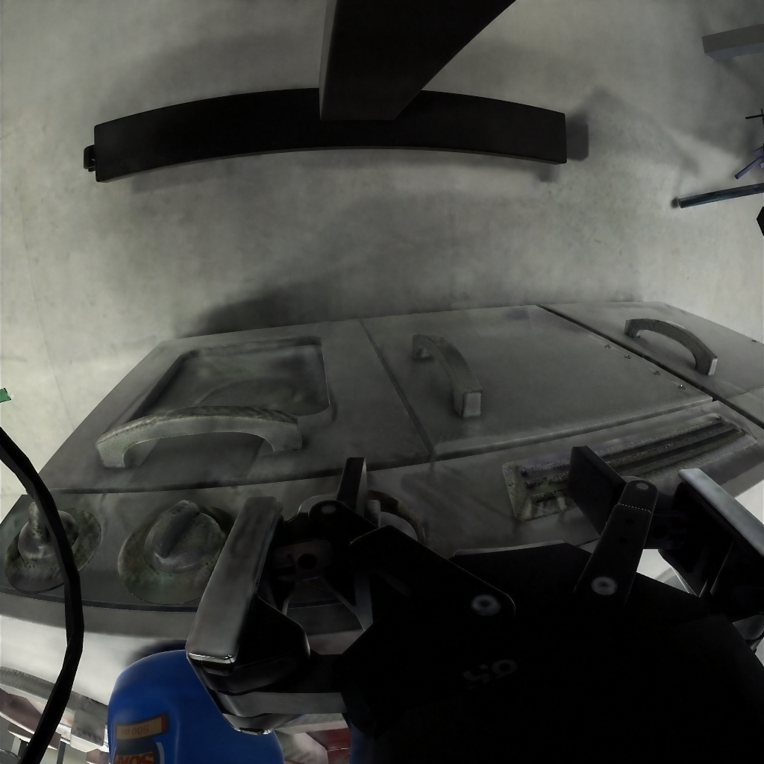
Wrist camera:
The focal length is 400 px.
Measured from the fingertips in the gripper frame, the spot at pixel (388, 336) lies 0.04 m left, 0.02 m up and 0.24 m forward.
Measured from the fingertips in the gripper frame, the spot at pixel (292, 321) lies 0.16 m left, 0.03 m up and 0.34 m forward.
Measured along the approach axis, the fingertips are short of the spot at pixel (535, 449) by 0.03 m.
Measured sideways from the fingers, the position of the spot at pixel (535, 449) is 0.04 m right.
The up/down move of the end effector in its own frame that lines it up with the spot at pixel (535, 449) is 0.01 m down.
